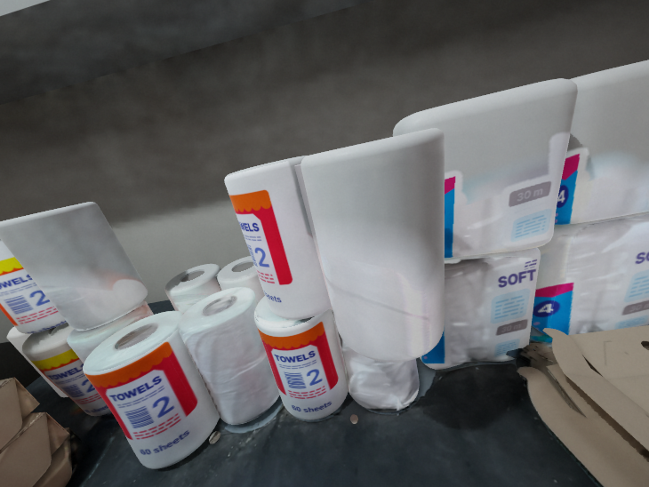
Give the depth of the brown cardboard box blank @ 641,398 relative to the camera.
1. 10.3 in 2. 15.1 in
1.
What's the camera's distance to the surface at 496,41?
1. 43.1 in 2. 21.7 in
2.
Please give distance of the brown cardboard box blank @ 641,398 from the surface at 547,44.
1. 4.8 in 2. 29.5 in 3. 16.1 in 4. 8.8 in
2.
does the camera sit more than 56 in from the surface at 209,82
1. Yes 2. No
2.
